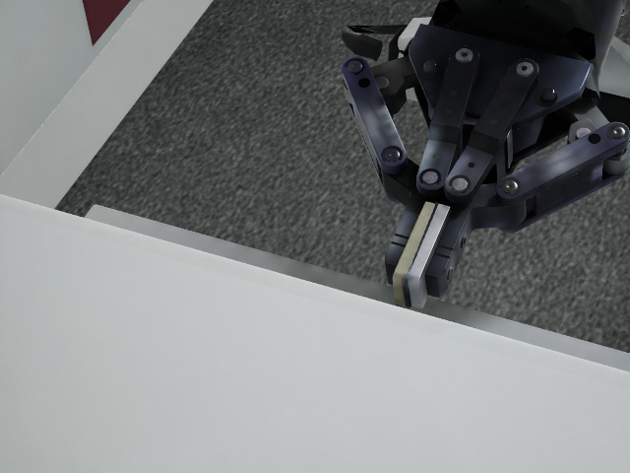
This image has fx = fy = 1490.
pixel 594,72 range from camera: 23.6 inches.
sensor-to-pixel 226,34 distance: 80.9 inches.
pixel 434,149 vs pixel 597,307 farther: Pixel 597,307.
nearer of pixel 293,350 and pixel 466,205: Pixel 293,350.
pixel 21,347 z-depth: 19.9 inches.
